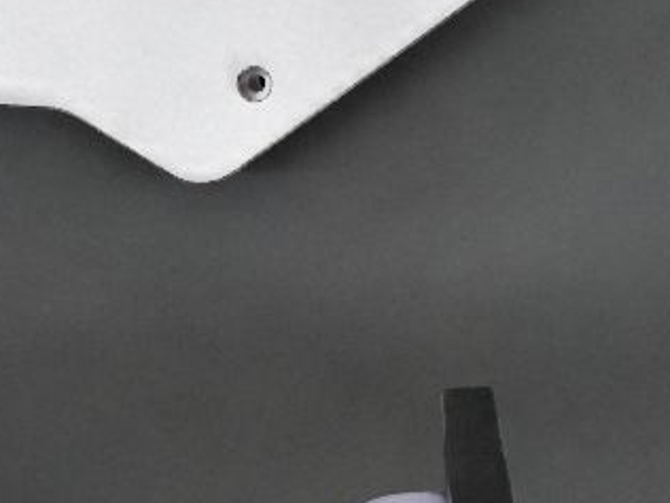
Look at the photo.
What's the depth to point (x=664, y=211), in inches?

9.9

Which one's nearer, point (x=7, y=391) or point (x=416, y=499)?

point (x=416, y=499)

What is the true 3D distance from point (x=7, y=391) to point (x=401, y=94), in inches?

4.3

